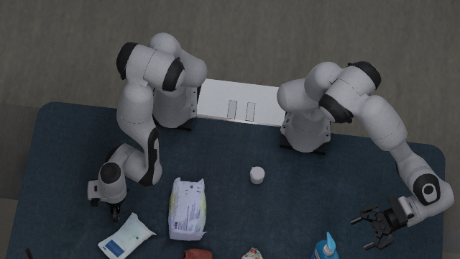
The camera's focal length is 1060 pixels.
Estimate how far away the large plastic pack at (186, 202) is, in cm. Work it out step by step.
Physical span ≈ 20.7 cm
Opposite edges: (186, 181), (187, 240)
Span in pixels = √((187 - 186)² + (240 - 181)²) = 59 px
Distance from the camera = focal length × physical span / span in pixels = 1060 × 20.7 / 59 = 371.9 cm
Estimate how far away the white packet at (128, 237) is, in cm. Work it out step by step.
Physical span ≈ 17.1 cm
Opposite edges: (108, 256), (143, 224)
Span in pixels = √((143 - 108)² + (256 - 224)²) = 47 px
Distance from the camera = focal length × physical span / span in pixels = 1060 × 17.1 / 47 = 385.7 cm
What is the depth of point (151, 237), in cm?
373.2
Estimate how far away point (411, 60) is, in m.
4.92
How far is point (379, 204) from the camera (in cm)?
381.0
